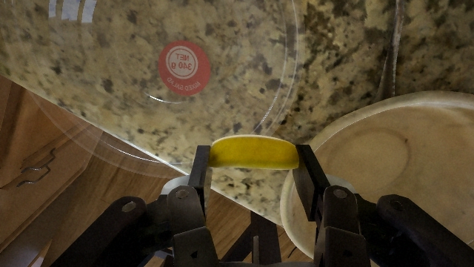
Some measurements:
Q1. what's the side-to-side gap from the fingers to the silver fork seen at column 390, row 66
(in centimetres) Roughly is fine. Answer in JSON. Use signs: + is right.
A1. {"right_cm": 13}

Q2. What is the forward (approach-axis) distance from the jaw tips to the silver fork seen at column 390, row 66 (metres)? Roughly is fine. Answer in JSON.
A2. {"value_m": 0.09}

